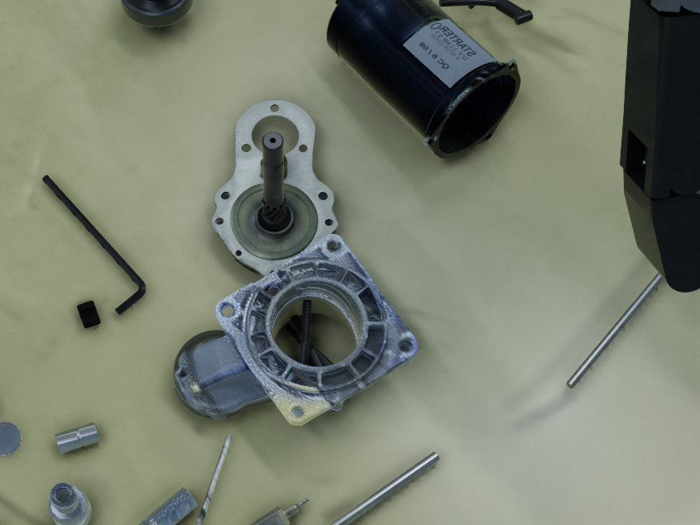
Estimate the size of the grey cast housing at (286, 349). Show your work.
Real span ≈ 12.9 cm
Edge pixels: (196, 414), (377, 286)
Span in the image = √((377 − 196)² + (414 − 286)²) = 222 px
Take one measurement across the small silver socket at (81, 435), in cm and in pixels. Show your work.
Real span ≈ 2.4 cm
Edge pixels: (58, 443), (97, 431)
Span in the image = √((97 − 58)² + (443 − 431)²) = 41 px
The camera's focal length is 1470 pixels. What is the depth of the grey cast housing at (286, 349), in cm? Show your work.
Depth = focal length × real span ÷ span in the image = 1470 × 12.9 ÷ 222 = 85.4 cm
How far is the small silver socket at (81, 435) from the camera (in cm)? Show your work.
Depth = focal length × real span ÷ span in the image = 1470 × 2.4 ÷ 41 = 86.0 cm
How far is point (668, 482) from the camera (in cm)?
85.9
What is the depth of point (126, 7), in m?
0.964
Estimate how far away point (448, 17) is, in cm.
92.5
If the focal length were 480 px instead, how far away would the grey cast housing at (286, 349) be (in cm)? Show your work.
Depth = focal length × real span ÷ span in the image = 480 × 12.9 ÷ 222 = 27.9 cm
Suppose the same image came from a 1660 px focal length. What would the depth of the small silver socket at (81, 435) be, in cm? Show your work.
Depth = focal length × real span ÷ span in the image = 1660 × 2.4 ÷ 41 = 97.2 cm
